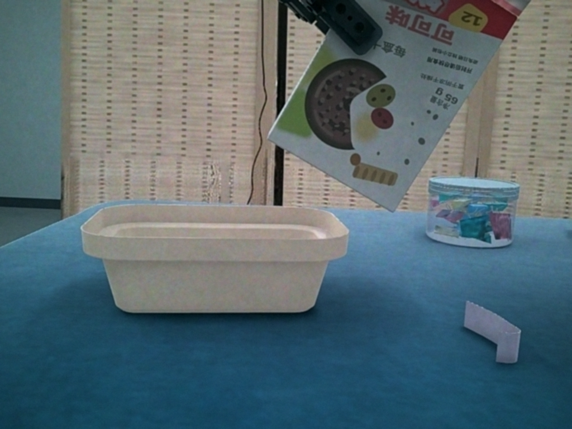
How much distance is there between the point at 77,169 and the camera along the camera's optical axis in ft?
4.543

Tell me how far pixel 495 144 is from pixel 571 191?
195mm

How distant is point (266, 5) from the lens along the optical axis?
130.8 centimetres

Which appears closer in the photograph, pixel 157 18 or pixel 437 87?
pixel 437 87

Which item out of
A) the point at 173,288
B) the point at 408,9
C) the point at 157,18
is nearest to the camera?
the point at 408,9

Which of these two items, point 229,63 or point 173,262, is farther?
point 229,63

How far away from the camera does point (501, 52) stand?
130.2 cm

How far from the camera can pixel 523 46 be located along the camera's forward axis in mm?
1293

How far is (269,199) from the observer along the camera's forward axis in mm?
1382

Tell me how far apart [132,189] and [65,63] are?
0.316 m

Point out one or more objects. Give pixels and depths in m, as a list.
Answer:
- small pink strip (499, 327): 0.381 m
- beige food container (244, 267): 0.408 m

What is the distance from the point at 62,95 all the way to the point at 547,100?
107.6 centimetres

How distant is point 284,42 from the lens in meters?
1.059

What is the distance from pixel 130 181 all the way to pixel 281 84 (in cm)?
50.0

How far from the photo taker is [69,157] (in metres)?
1.377

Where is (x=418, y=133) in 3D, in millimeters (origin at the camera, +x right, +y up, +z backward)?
(88, 54, -397)

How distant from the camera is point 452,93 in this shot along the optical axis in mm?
393

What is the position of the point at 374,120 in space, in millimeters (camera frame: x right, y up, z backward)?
(58, 62, -395)
